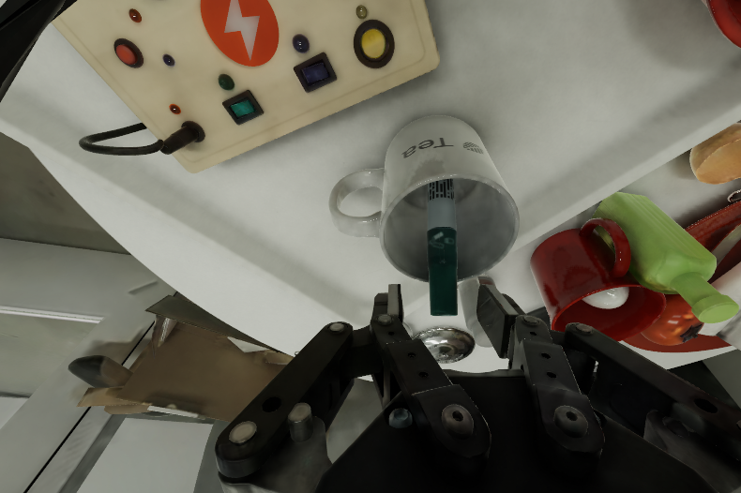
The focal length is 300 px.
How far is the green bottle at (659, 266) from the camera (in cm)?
22.7
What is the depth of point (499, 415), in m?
0.078
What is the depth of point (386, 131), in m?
0.234
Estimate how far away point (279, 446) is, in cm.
7.5
